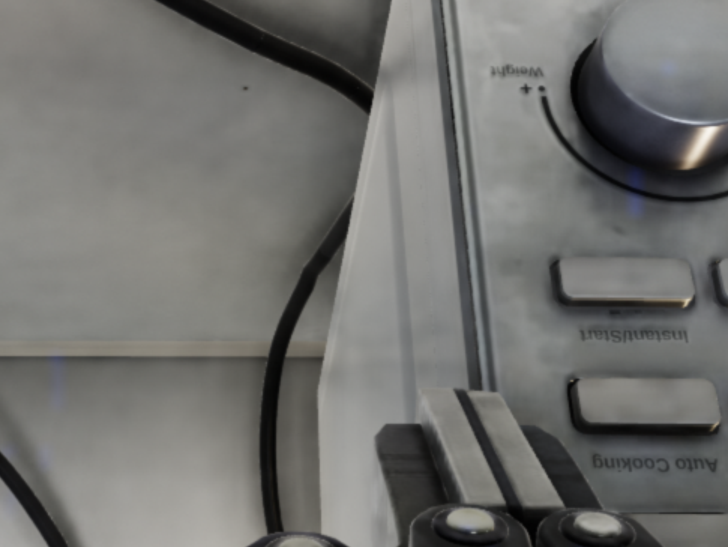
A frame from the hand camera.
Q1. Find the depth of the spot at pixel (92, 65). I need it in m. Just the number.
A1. 0.340

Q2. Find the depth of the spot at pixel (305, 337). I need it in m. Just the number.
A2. 0.521

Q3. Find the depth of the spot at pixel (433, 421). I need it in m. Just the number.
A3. 0.153

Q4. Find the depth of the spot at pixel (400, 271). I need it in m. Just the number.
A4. 0.263

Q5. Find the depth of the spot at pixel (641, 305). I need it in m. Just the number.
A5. 0.200

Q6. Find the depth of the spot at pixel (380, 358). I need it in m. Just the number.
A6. 0.292

